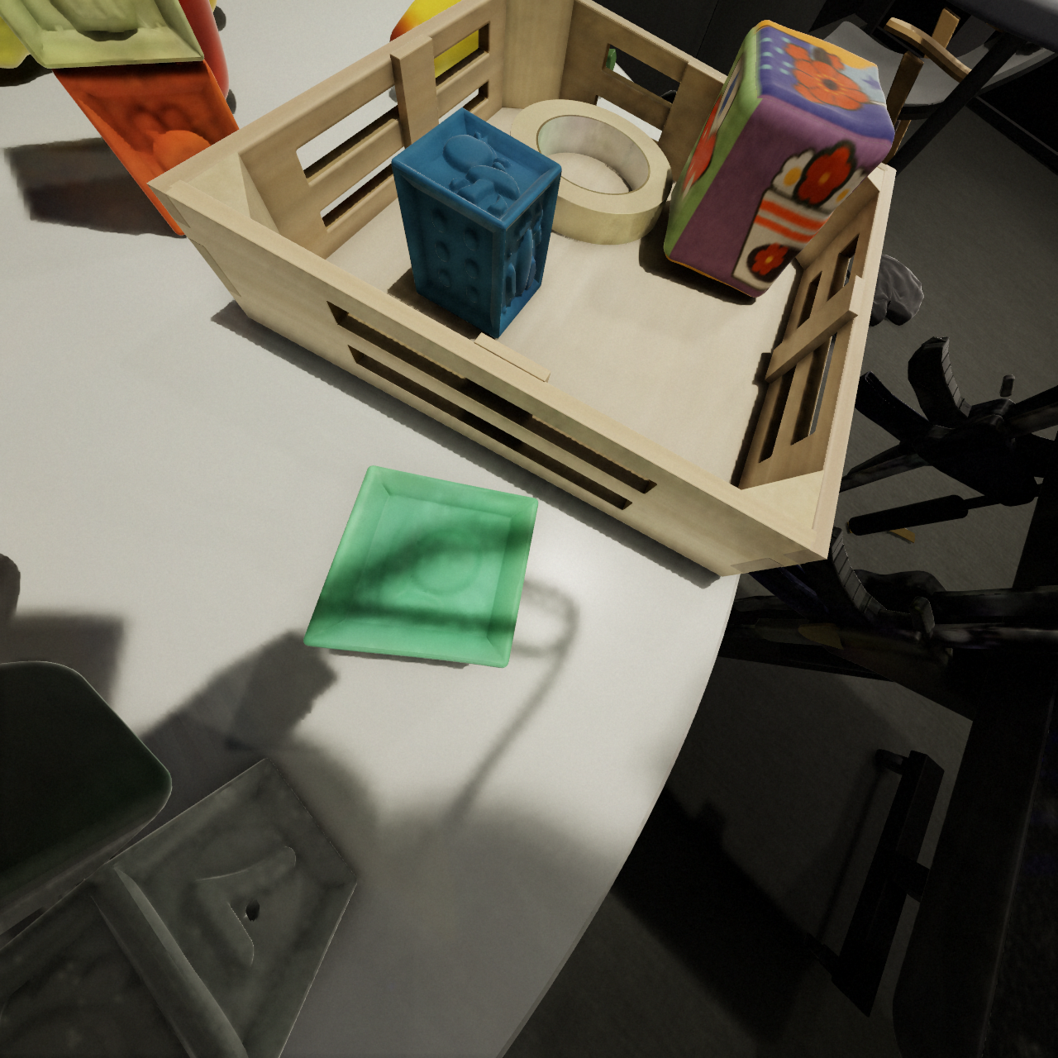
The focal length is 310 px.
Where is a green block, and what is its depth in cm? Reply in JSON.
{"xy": [410, 536], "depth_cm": 9.3}
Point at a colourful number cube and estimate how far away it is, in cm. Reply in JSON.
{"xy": [758, 209], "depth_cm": 17.2}
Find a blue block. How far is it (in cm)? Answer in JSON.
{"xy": [505, 218], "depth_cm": 12.6}
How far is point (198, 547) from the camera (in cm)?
12.8
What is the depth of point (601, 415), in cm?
11.4
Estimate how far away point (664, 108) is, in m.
0.221
